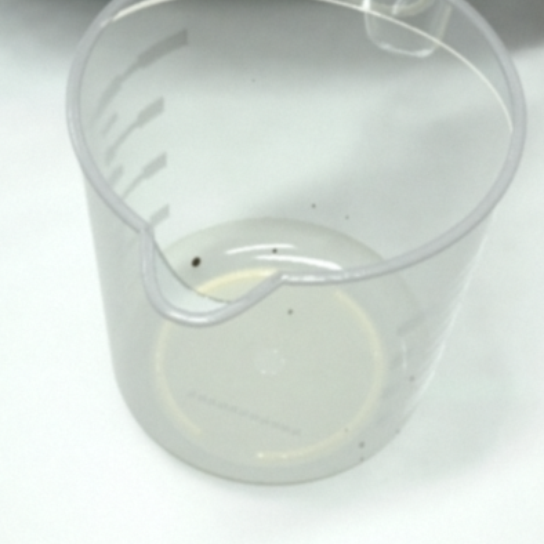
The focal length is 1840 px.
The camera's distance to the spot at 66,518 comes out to 375 mm.
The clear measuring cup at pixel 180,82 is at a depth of 374 mm.
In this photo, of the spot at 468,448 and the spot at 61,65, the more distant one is the spot at 61,65.
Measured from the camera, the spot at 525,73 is 457 mm away.
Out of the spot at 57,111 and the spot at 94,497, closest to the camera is the spot at 94,497.
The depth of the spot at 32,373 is 395 mm.
